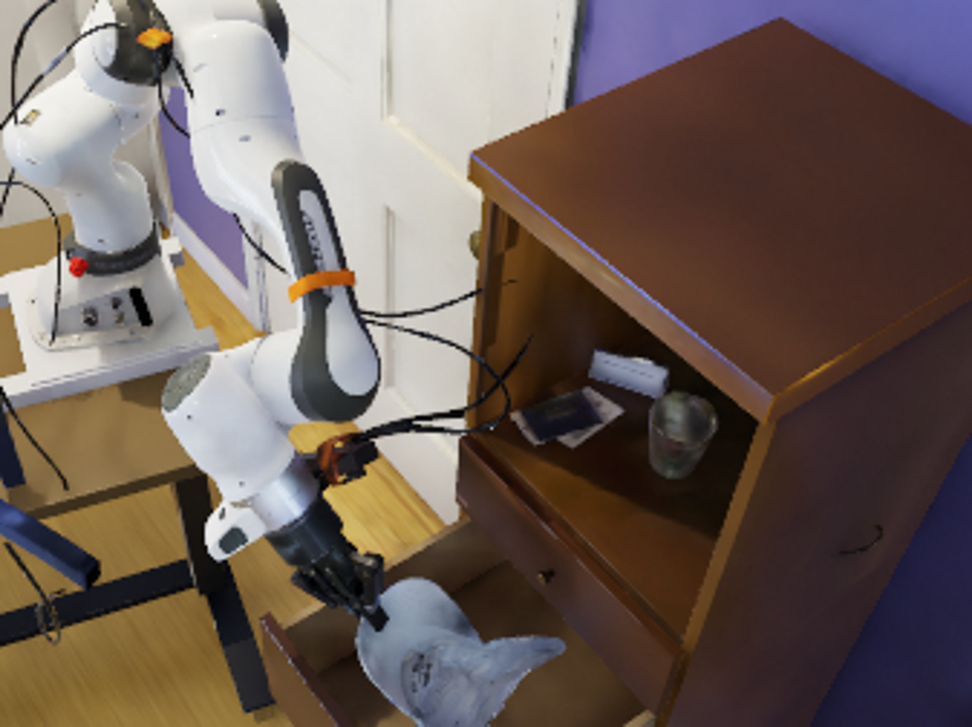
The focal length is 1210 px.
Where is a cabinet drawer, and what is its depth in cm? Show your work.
Position in the image: (488, 506)
Opposite edges: (458, 458), (671, 687)
Apparent span = √((671 - 458)² + (687 - 458)²) = 313 px
True span ≈ 35.2 cm
Depth = focal length × true span / apparent span = 1210 × 35.2 / 313 = 136.1 cm
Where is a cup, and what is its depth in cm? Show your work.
Position in the image: (685, 422)
Opposite edges: (683, 392), (683, 476)
Apparent span = 476 - 392 = 84 px
True span ≈ 9.1 cm
Depth = focal length × true span / apparent span = 1210 × 9.1 / 84 = 131.1 cm
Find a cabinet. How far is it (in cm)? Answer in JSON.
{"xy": [780, 180], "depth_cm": 106.5}
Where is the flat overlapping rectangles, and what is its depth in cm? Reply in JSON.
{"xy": [560, 419], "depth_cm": 137.7}
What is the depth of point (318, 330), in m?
1.155
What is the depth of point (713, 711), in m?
1.380
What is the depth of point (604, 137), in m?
1.108
